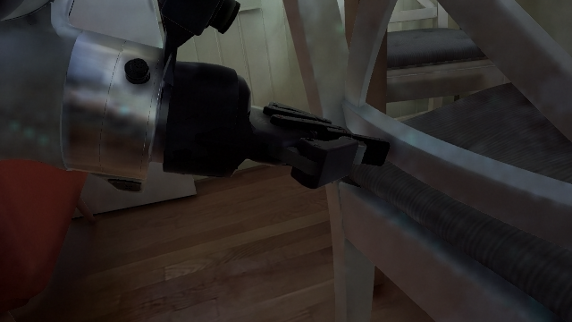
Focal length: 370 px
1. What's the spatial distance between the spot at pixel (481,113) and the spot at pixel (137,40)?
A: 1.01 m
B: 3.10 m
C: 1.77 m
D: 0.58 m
A
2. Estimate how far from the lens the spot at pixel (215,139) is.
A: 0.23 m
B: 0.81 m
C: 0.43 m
A
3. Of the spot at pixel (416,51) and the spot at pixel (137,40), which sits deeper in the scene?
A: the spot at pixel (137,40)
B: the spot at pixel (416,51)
A
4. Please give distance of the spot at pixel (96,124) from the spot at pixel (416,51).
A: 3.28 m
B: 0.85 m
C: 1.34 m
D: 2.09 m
B
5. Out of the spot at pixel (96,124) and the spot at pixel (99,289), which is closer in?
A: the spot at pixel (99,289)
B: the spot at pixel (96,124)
B
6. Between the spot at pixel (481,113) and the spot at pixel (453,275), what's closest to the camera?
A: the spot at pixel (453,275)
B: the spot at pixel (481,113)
A
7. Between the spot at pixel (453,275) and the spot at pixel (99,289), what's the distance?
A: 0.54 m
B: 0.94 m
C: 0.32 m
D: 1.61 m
B
